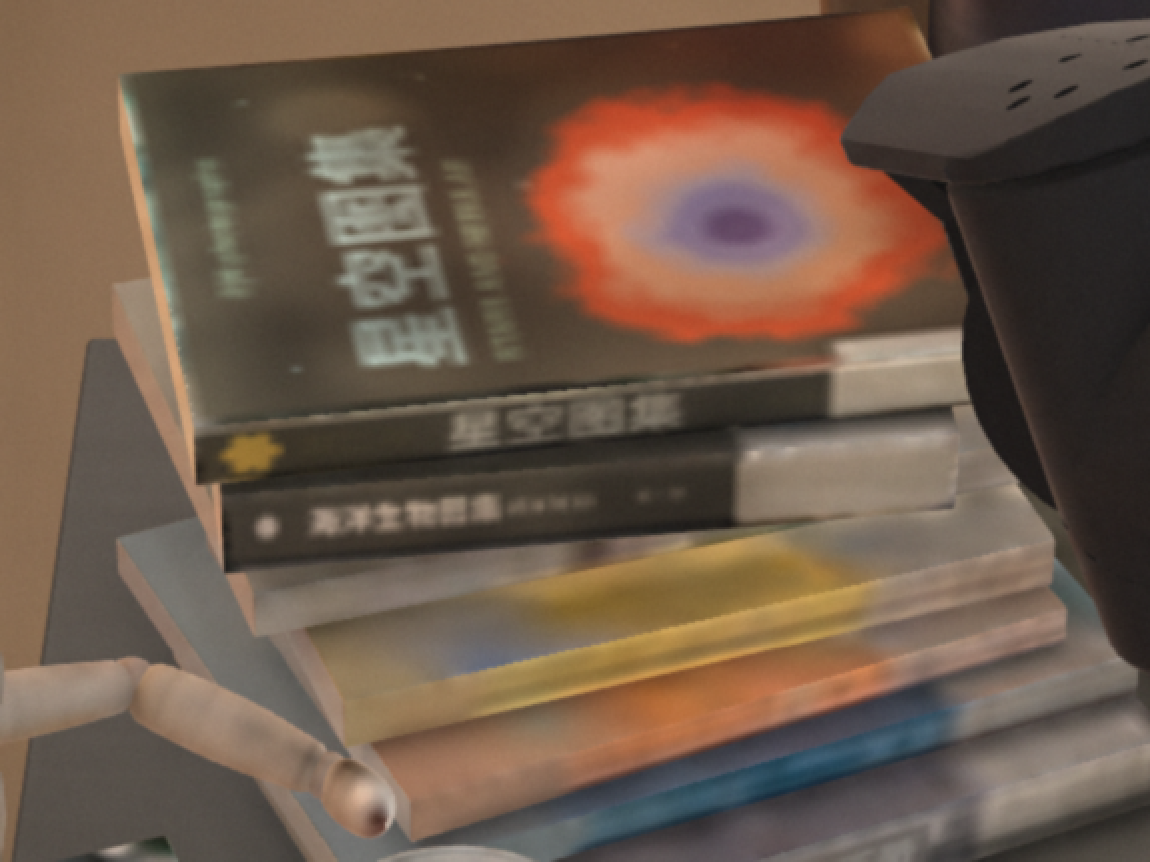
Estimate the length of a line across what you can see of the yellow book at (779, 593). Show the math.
Physical span ≈ 21.8 cm
Endpoints: (313, 689), (1054, 538)
Span in pixels = √((1054 − 313)² + (689 − 538)²) = 756 px
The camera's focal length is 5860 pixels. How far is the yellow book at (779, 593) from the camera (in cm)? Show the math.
Distance from the camera = focal length × physical span ÷ span in pixels = 5860 × 21.8 ÷ 756 = 169.0 cm
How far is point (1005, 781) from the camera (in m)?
1.65
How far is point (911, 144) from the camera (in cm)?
120.4
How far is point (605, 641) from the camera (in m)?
1.62
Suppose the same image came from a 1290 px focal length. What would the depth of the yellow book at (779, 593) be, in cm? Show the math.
Distance from the camera = focal length × physical span ÷ span in pixels = 1290 × 21.8 ÷ 756 = 37.2 cm
